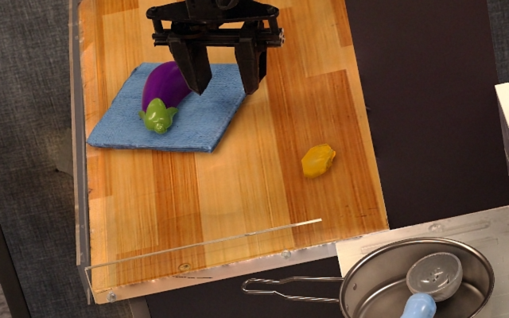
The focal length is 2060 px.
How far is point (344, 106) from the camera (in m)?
1.507
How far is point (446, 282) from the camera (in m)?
1.312
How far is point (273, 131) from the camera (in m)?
1.498
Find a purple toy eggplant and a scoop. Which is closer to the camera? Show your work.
Purple toy eggplant: at (172, 83), depth ≈ 153.8 cm
Scoop: at (434, 278), depth ≈ 131.7 cm
Depths: 131.7 < 153.8
Closer: scoop
